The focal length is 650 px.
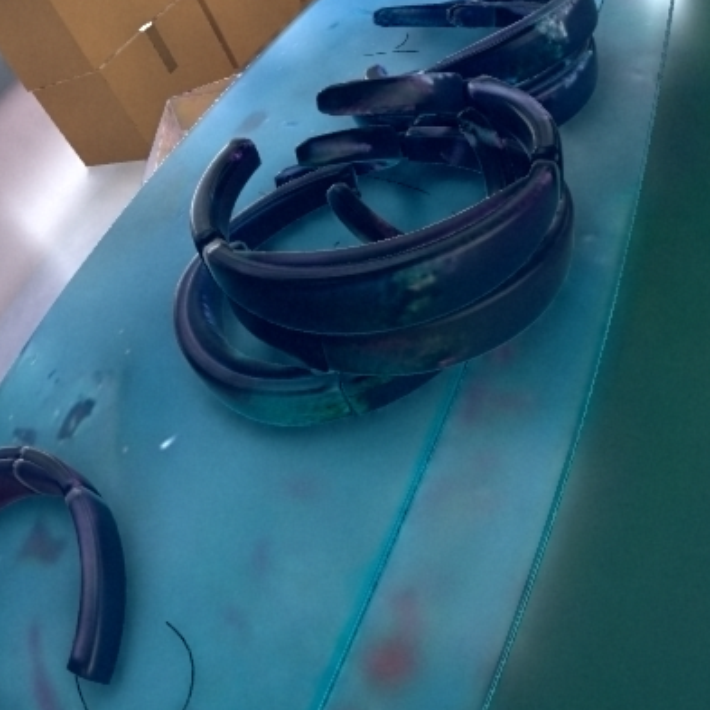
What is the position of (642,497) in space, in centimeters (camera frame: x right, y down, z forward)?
(10.2, 5.0, 21.1)

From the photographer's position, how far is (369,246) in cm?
21.8

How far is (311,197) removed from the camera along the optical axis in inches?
14.18

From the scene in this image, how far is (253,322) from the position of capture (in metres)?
0.27

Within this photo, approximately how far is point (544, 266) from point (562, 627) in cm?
13.2

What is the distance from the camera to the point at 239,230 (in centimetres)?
35.0

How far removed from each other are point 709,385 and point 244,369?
7.46 inches

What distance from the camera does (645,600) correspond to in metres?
0.19

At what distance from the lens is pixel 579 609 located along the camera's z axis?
197 millimetres

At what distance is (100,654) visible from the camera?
0.23 metres

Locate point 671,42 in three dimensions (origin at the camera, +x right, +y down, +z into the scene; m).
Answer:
(0.210, -0.215, 0.371)

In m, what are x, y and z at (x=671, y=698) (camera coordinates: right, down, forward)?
(0.098, 0.108, 0.168)

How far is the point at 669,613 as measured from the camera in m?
0.18

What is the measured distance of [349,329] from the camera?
0.23 meters

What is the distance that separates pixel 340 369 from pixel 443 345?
4.2 cm
